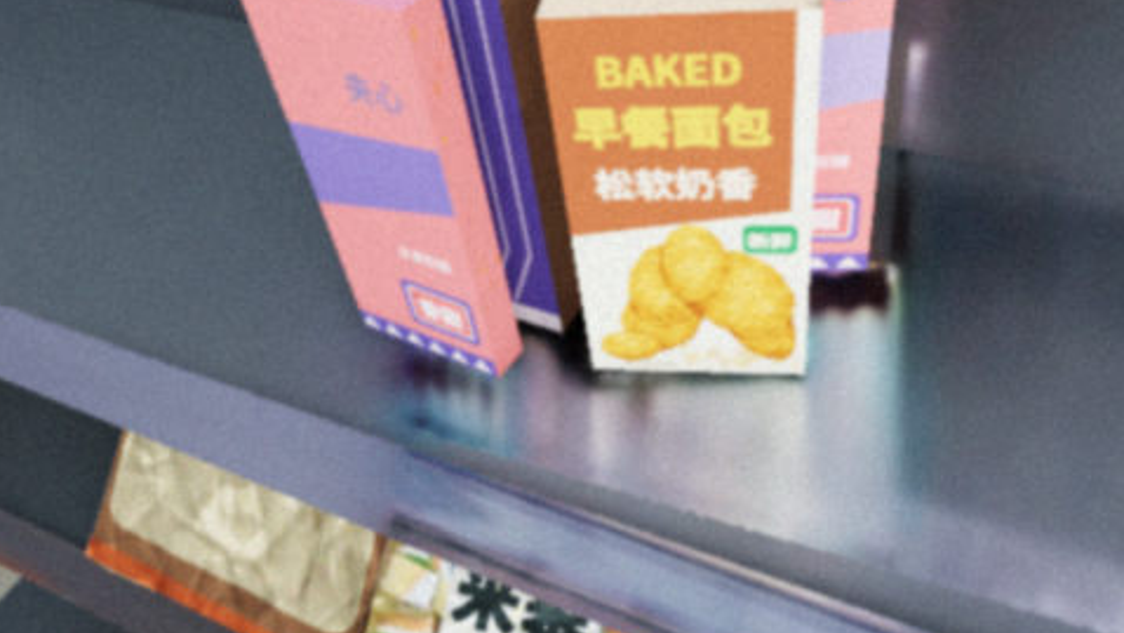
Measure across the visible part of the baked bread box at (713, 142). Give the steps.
Real size ≈ 10.4 cm
Opposite edges: (555, 138), (815, 145)
Apparent size = √((815 - 555)² + (145 - 138)²) = 260 px
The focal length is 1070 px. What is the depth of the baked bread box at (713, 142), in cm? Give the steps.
Distance from the camera = focal length · real size / apparent size = 1070 · 10.4 / 260 = 42.8 cm
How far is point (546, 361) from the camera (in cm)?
55.1
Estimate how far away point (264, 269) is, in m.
0.628
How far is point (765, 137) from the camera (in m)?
0.422
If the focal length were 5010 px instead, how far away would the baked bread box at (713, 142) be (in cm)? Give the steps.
Distance from the camera = focal length · real size / apparent size = 5010 · 10.4 / 260 = 200.4 cm
